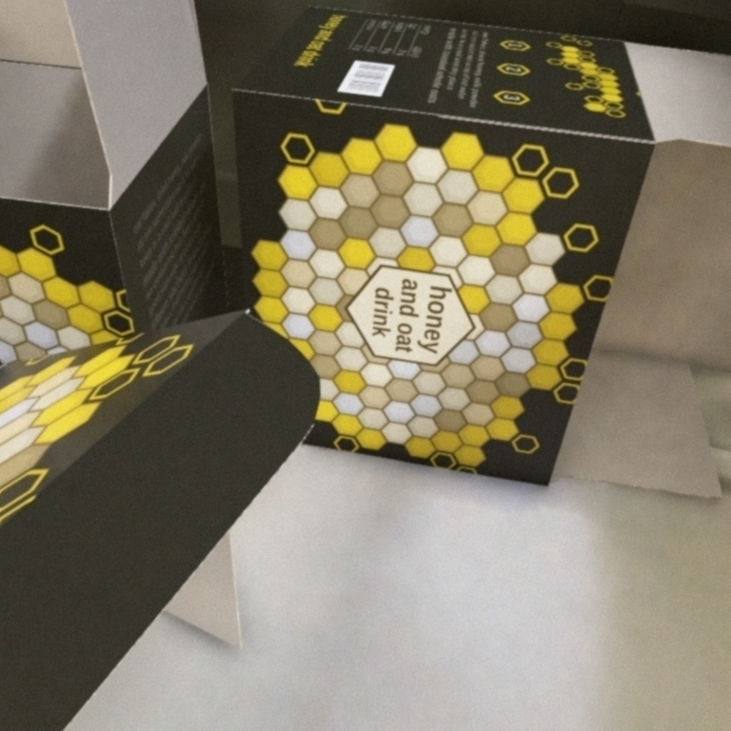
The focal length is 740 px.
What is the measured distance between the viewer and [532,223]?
0.205m

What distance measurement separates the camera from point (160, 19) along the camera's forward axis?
0.212 metres

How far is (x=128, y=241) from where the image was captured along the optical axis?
8.12 inches

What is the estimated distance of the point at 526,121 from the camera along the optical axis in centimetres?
19.0

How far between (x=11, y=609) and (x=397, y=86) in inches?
6.55

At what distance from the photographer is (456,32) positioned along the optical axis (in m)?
0.245

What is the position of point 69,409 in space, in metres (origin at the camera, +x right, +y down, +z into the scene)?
(-0.048, 0.007, 0.121)

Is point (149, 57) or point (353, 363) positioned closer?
point (149, 57)

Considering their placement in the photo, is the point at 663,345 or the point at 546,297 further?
the point at 663,345

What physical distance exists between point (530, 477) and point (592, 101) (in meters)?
0.132

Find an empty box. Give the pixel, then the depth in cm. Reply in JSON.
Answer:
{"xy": [513, 223], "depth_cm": 20.6}

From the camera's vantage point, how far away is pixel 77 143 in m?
0.277

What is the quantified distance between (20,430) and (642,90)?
0.187 meters

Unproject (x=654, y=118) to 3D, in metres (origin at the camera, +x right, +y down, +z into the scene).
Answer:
(0.078, -0.067, 0.196)

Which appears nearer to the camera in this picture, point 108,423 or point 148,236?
point 108,423

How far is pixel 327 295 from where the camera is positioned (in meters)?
0.234

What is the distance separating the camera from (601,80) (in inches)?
8.54
